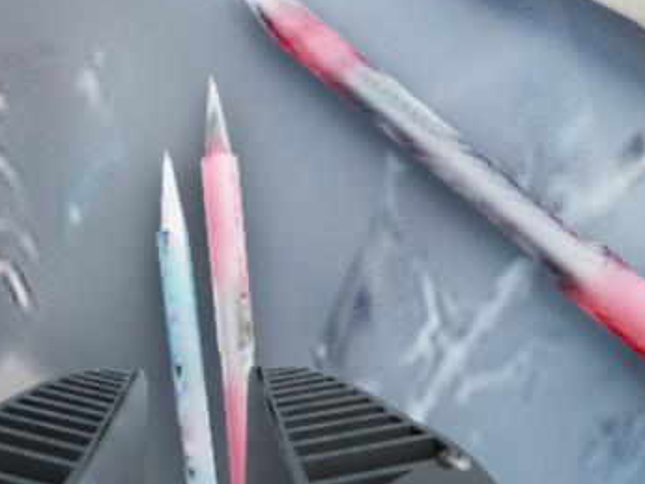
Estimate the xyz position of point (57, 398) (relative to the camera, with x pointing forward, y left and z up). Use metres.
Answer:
(0.094, 0.041, -0.024)

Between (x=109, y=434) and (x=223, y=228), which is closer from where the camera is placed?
(x=109, y=434)

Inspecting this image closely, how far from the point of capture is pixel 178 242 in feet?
0.468

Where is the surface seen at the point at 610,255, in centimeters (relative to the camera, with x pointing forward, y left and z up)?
(15.6, -6.3, -0.3)

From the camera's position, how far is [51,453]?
0.079 m

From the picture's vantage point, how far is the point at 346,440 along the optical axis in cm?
8.6

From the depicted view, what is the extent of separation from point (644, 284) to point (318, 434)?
0.101 metres

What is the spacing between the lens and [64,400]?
93 millimetres

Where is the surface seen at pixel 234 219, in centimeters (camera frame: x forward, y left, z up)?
(14.7, 2.1, 0.5)

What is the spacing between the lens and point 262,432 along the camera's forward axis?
9.5cm

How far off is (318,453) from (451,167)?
8.6cm

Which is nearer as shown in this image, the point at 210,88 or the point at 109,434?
the point at 109,434

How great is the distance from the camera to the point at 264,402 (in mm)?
95

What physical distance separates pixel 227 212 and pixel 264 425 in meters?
0.063

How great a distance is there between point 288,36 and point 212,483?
103 millimetres

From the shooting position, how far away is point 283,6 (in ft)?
0.472

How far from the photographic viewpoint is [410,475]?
0.253 ft

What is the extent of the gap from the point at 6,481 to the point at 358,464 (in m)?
0.042

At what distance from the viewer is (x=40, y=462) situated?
74mm

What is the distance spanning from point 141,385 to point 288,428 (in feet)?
0.107
